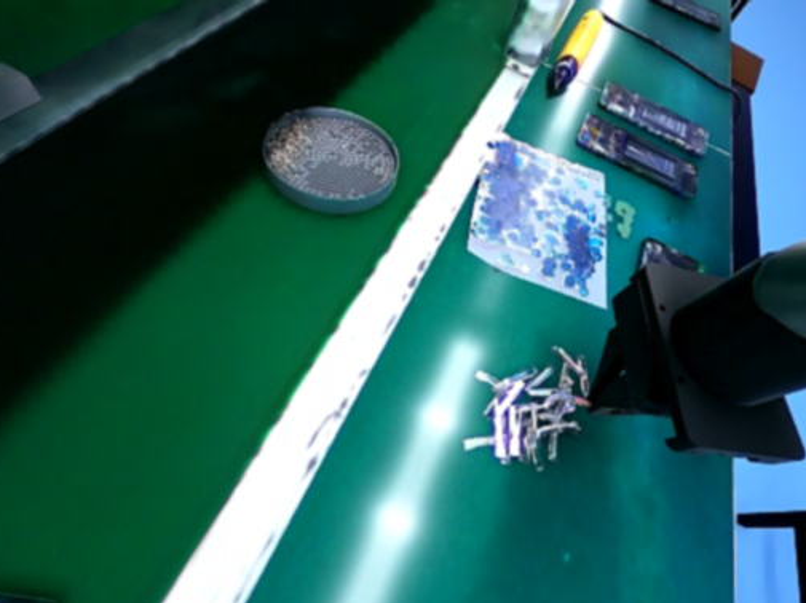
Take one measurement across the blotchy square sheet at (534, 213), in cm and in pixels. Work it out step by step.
Physical span ≈ 14.6 cm
Edge pixels: (477, 193), (606, 239)
Span in pixels = √((606 − 477)² + (239 − 193)²) = 137 px
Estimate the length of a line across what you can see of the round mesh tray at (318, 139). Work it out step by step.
Physical span ≈ 12.2 cm
Edge pixels: (263, 160), (399, 160)
Span in pixels = 399 − 263 = 136 px
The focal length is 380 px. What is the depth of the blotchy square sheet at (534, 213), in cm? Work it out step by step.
Distance from the camera = focal length × physical span ÷ span in pixels = 380 × 14.6 ÷ 137 = 40.5 cm
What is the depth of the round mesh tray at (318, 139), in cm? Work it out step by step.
Distance from the camera = focal length × physical span ÷ span in pixels = 380 × 12.2 ÷ 136 = 34.1 cm
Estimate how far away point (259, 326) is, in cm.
27.0
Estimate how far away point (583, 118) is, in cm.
49.6
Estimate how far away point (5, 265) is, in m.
0.251
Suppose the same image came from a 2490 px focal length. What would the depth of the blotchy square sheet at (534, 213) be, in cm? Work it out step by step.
Distance from the camera = focal length × physical span ÷ span in pixels = 2490 × 14.6 ÷ 137 = 265.4 cm
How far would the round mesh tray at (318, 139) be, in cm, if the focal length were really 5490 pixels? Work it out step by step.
Distance from the camera = focal length × physical span ÷ span in pixels = 5490 × 12.2 ÷ 136 = 492.5 cm
